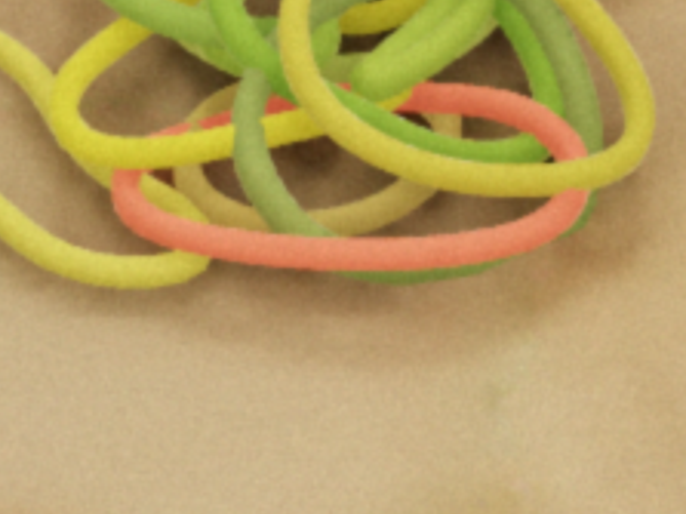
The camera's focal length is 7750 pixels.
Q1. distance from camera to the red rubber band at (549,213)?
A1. approx. 0.703 m

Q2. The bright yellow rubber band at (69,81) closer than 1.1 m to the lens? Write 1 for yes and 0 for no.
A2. 1

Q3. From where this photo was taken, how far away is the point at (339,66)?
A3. approx. 0.723 m

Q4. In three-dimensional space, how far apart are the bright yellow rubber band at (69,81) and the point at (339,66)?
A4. approx. 0.026 m

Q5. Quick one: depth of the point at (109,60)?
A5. approx. 0.721 m

